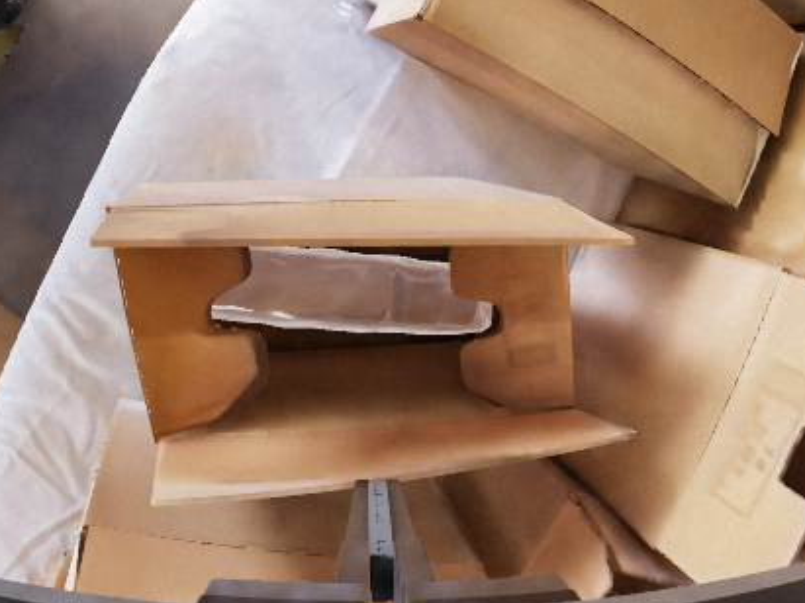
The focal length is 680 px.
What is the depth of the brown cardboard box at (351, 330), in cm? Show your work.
Actual span: about 17.3 cm
Edge pixels: (133, 346), (571, 315)
Span in pixels = sqrt((571 - 133)^2 + (346 - 315)^2) = 439 px
Distance from the camera = focal length * actual span / span in pixels = 680 * 17.3 / 439 = 26.8 cm
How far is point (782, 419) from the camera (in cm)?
20.9
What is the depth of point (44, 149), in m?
0.885
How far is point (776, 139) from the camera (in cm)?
28.6
